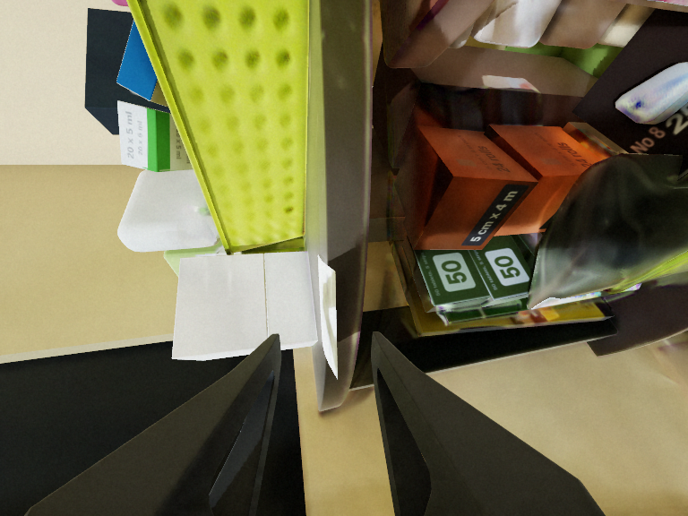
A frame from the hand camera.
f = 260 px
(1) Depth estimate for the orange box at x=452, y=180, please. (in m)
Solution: 0.195 m
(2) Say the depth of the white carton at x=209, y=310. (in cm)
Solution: 19.5 cm
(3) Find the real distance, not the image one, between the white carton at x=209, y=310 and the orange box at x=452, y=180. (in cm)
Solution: 20.8 cm
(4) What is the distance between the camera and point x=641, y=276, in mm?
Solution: 217 mm
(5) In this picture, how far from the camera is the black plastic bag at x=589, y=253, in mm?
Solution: 209 mm
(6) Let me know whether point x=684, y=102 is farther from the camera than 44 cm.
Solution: no
